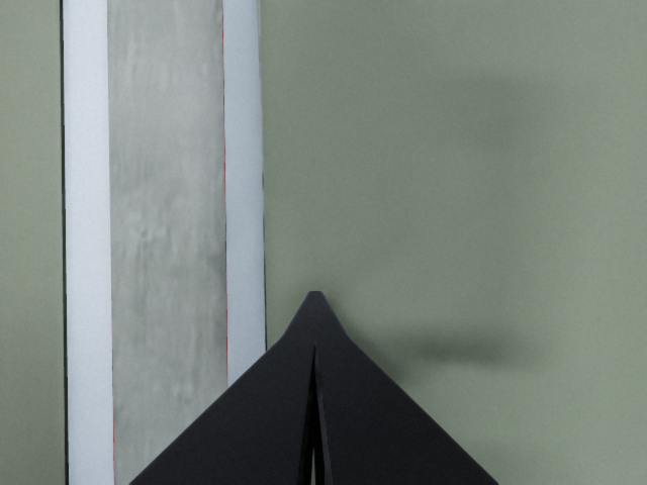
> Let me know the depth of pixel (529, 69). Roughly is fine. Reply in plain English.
In camera coordinates, pixel (529, 69) has a depth of 4 inches.
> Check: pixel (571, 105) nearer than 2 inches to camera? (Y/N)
N
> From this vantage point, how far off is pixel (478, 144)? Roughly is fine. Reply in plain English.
Along the camera's viewing axis, pixel (478, 144) is 5 inches out.
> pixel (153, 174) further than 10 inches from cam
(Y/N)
N
